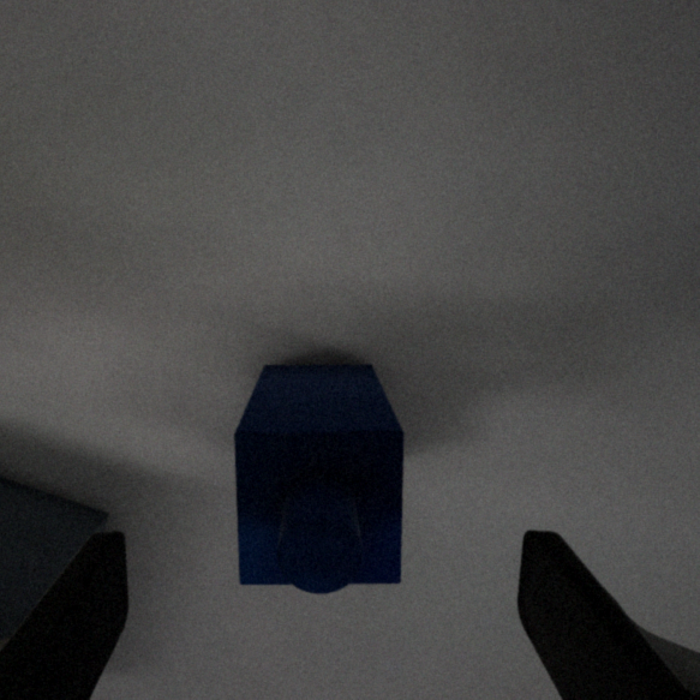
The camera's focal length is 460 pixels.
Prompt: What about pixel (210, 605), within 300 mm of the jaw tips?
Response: yes

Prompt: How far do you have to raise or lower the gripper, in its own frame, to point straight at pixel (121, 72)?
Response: 133 mm up

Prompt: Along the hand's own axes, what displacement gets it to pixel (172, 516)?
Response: 64 mm to the left / 46 mm down / 80 mm forward

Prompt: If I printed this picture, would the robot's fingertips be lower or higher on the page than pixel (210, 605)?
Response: higher

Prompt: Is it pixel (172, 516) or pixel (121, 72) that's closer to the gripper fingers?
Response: pixel (172, 516)

